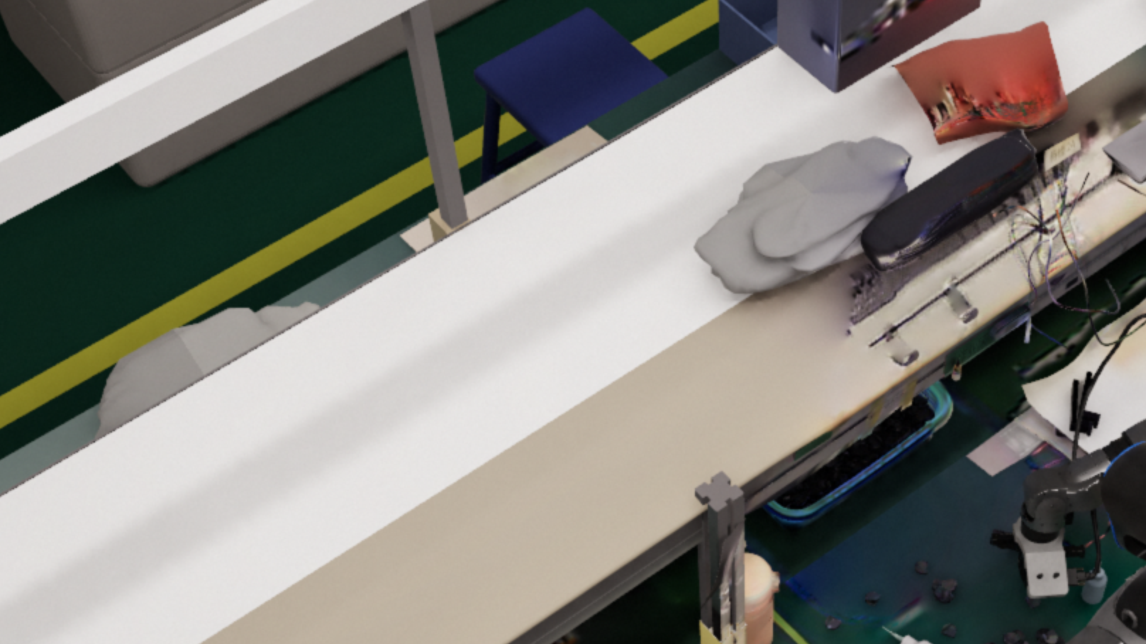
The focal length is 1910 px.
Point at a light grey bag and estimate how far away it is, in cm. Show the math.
Pixel: (768, 230)
Edge pixels: (699, 256), (907, 170)
Size in the image = √((907 - 699)² + (256 - 170)²) = 225 px
Real size ≈ 27.6 cm
Depth = focal length · real size / size in the image = 1910 · 27.6 / 225 = 234.3 cm
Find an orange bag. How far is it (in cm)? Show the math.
Pixel: (969, 85)
Edge pixels: (917, 101), (1059, 71)
Size in the image = √((1059 - 917)² + (101 - 71)²) = 145 px
Real size ≈ 18.4 cm
Depth = focal length · real size / size in the image = 1910 · 18.4 / 145 = 242.4 cm
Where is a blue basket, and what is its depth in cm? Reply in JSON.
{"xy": [943, 406], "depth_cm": 257.4}
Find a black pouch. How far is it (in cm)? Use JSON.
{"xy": [955, 197], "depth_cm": 223.9}
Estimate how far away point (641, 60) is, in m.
3.50
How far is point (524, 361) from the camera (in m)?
2.19
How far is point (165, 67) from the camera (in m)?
1.90
